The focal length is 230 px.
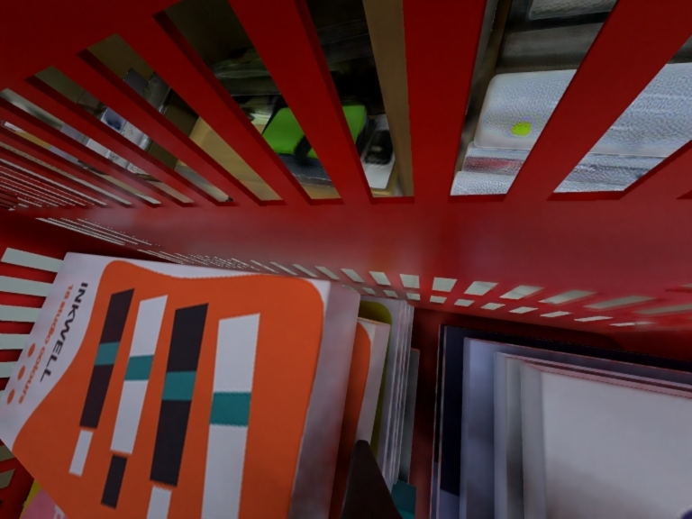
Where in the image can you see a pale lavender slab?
(475, 397)

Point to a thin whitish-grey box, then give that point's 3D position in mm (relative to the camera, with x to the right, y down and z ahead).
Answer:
(388,462), at (25, 120, 134)

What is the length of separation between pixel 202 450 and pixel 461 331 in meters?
0.14

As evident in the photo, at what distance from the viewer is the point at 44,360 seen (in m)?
0.14

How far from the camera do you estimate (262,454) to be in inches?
2.83

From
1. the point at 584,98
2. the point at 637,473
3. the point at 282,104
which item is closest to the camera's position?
the point at 584,98

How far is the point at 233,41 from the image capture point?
1.656ft

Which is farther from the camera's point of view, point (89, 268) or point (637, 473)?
point (89, 268)

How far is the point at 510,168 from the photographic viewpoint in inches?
9.97

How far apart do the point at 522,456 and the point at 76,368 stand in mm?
215

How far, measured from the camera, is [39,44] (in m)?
0.03

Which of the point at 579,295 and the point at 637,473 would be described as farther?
the point at 579,295

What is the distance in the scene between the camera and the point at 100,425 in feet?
0.34

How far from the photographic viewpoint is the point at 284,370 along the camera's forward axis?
77 mm

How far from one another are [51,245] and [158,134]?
0.20 m

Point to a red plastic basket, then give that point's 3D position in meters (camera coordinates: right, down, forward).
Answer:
[620, 62], at (0.027, -0.019, 0.022)

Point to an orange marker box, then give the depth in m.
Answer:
(366,355), 0.102 m

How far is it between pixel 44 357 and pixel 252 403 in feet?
0.52

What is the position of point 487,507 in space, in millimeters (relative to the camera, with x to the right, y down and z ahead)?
(64, 112, 103)

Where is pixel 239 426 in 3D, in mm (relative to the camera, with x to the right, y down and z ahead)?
(-36, 57, 77)

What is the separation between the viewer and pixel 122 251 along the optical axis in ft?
0.61
